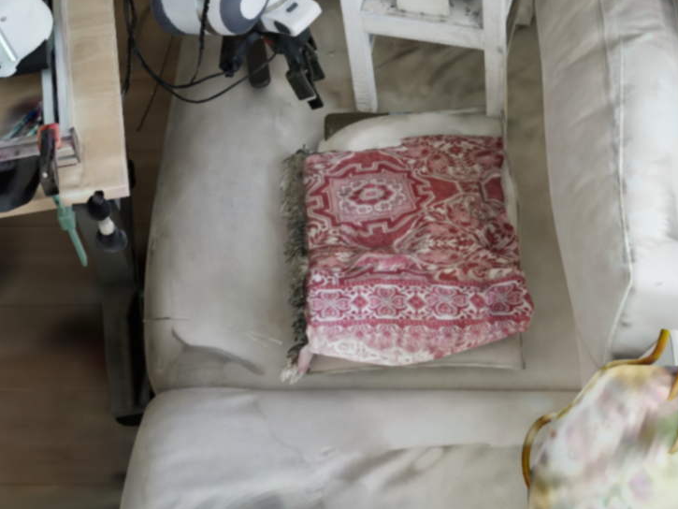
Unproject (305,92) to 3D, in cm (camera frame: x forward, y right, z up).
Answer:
(236.5, -5.5, 26.5)

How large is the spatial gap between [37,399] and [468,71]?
3.316 ft

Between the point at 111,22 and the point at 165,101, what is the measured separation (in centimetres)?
88.1

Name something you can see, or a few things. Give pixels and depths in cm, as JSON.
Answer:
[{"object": "red patterned cushion", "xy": [399, 283], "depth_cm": 216.1}, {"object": "white pillow", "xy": [383, 133], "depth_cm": 241.2}]

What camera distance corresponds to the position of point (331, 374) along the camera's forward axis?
2.305 meters

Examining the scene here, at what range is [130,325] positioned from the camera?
2.680 metres

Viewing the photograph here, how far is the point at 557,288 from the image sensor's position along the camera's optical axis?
7.752 ft

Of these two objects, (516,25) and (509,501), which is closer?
(509,501)

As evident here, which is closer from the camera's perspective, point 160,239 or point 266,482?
point 266,482

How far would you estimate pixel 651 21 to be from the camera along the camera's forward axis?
2130mm

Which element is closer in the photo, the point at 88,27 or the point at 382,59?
the point at 88,27

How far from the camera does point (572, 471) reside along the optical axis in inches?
68.66

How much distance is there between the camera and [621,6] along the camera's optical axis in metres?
2.155

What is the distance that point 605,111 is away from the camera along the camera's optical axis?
2.061 metres

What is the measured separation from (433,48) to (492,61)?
314mm

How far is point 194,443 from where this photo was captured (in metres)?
2.201

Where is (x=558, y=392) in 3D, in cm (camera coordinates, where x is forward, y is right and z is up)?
(227.2, 34.4, -21.6)

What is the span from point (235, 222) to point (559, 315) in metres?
0.549
